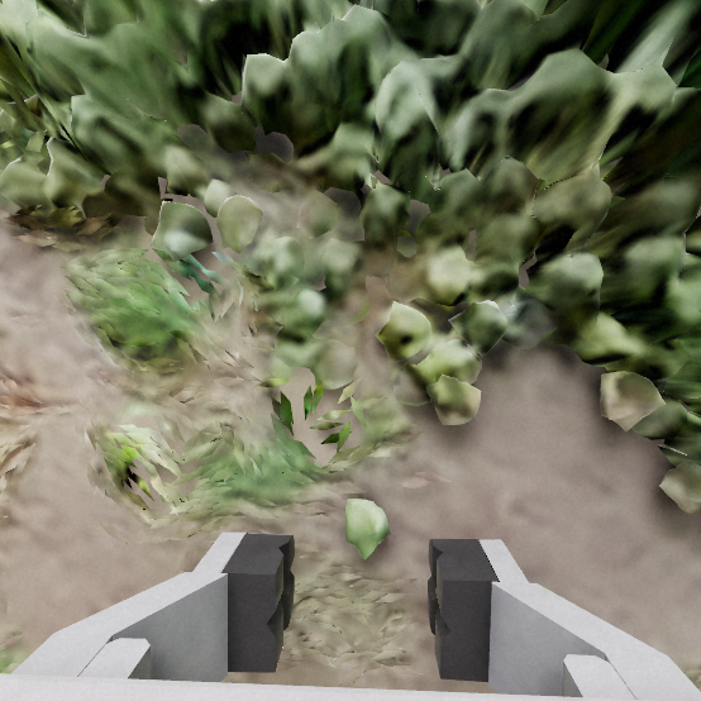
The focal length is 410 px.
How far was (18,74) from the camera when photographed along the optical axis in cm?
10.1

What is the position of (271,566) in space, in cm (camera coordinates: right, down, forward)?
(-1.4, 3.8, 7.3)

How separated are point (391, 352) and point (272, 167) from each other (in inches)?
2.18

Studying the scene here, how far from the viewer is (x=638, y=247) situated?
0.283 feet

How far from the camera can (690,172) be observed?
7.9 cm

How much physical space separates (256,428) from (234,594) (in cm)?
4.5

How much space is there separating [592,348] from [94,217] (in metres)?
0.129

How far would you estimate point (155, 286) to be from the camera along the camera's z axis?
10.8 centimetres

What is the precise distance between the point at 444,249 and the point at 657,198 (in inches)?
1.69

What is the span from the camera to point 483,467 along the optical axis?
0.354ft

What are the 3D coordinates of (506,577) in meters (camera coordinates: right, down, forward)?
(0.027, 0.039, 0.069)

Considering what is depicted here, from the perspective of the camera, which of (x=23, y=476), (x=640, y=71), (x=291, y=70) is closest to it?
(x=640, y=71)

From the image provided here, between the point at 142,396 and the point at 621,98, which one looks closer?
the point at 621,98

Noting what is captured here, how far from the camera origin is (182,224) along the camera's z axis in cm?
9.8

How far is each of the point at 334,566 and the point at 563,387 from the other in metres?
0.077

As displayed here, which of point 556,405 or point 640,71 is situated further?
point 556,405

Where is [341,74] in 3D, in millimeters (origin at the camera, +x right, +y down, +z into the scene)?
(-2, -62, 94)

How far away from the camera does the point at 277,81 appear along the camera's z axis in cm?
9.5

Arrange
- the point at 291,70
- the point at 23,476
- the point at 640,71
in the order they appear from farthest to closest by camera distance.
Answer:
the point at 23,476 → the point at 291,70 → the point at 640,71

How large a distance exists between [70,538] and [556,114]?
0.156 meters

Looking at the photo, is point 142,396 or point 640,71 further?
point 142,396

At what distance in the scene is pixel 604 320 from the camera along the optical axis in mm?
98

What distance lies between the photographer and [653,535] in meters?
0.106
